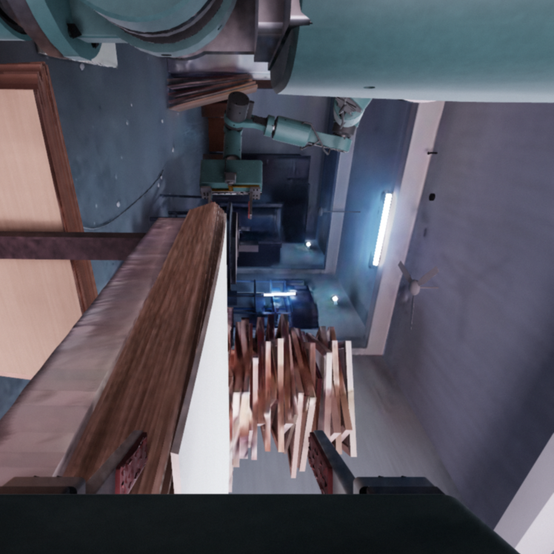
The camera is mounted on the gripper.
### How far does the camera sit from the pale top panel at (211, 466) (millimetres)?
311

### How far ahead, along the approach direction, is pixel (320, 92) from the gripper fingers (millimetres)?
77

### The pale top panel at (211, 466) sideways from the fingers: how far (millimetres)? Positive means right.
-21

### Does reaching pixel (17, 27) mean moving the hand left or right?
left

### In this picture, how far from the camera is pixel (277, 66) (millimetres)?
268

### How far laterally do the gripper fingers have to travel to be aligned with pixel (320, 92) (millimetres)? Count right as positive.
+67

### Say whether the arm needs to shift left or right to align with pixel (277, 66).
right

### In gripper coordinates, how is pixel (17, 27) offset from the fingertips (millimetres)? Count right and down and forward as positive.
[-164, -287, +75]

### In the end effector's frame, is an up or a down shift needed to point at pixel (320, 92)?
up

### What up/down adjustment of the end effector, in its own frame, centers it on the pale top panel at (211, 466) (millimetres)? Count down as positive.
+72

